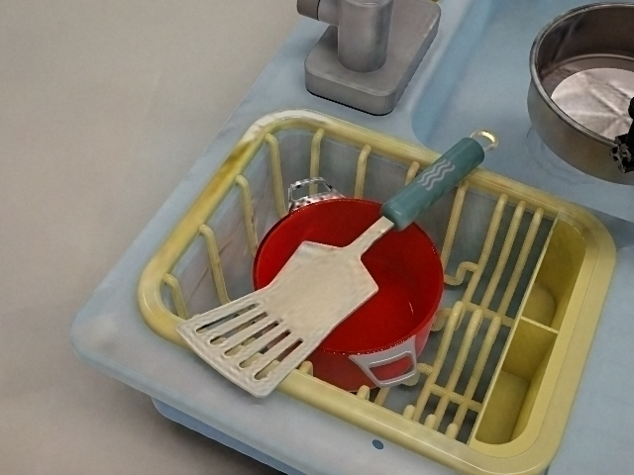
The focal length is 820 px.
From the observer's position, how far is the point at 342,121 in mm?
408

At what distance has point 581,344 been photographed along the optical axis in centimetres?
33.5

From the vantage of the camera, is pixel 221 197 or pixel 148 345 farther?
pixel 221 197

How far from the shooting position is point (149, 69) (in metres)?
0.585

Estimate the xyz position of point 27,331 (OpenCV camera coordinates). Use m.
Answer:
(-0.160, 0.052, 0.454)

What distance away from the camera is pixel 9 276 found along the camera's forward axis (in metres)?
0.476

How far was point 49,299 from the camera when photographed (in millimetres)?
467

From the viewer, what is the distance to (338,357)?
0.349 m

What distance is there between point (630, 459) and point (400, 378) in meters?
0.092

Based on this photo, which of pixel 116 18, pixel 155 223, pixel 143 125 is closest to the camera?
pixel 155 223

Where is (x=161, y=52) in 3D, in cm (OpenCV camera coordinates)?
(-11.2, -13.4, 59.6)

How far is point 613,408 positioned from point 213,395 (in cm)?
15.7

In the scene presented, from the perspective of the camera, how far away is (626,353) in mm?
336

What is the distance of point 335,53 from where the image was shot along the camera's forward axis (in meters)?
0.425

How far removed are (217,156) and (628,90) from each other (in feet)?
0.676

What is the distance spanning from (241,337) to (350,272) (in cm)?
5.4

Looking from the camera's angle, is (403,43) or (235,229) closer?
(235,229)
